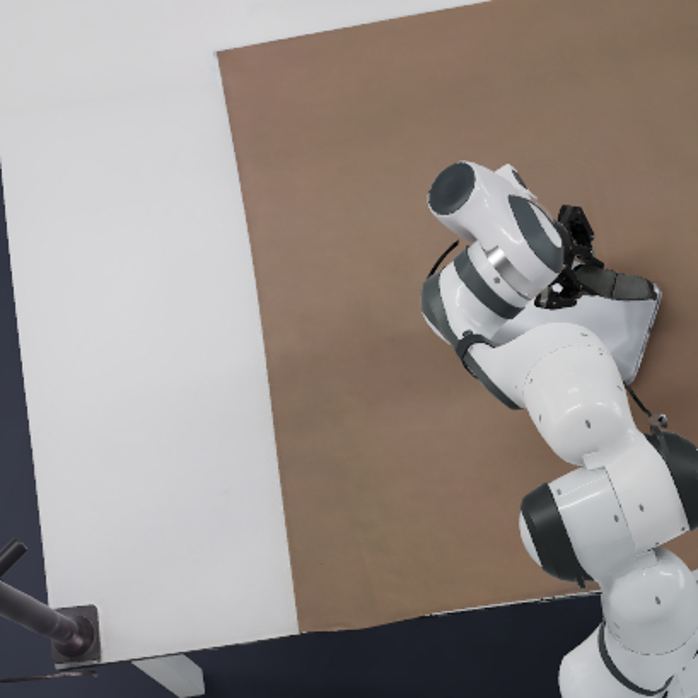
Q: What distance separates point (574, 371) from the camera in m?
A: 3.17 m.
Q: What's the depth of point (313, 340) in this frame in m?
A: 3.83 m.
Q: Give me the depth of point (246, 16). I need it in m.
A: 3.96 m.
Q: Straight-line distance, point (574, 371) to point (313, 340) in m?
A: 0.72 m.
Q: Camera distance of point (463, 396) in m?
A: 3.79 m.
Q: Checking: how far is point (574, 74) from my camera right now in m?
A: 3.87 m.
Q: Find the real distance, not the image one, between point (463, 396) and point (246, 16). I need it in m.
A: 0.61 m.
